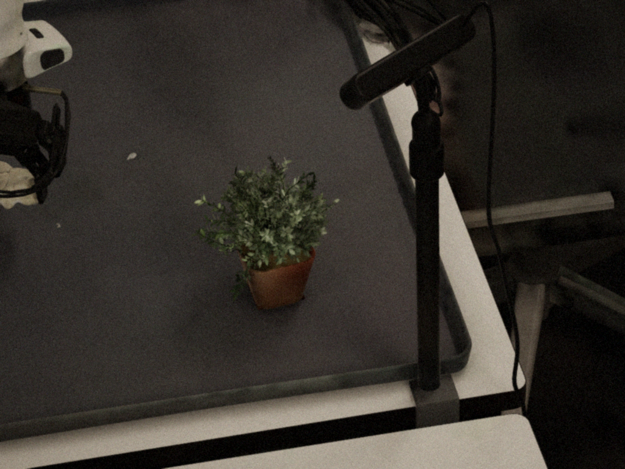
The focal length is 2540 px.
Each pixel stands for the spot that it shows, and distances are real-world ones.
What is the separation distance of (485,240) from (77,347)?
2.453 feet

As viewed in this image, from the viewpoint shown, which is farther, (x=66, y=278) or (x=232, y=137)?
(x=232, y=137)

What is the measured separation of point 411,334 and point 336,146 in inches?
14.05

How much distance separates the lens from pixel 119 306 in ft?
9.513

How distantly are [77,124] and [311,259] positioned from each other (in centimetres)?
47.0

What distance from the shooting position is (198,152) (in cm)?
311.7

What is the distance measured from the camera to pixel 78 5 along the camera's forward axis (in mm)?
3352

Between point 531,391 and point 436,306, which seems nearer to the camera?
point 436,306

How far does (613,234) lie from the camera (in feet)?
11.277

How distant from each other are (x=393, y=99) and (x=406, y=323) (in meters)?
0.429

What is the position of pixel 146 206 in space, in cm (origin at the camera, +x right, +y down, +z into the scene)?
(-19.9, -3.3, 303.9)

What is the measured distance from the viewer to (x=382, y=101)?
10.333 ft

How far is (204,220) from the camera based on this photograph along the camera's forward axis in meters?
3.016

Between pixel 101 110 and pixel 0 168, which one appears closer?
pixel 0 168

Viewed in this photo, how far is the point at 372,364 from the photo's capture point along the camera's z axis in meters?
2.813

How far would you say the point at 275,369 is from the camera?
281.0 centimetres

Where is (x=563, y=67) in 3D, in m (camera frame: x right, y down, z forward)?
(0.354, -0.236, 3.595)

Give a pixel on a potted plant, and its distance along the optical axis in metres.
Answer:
(274,245), 2.798 metres
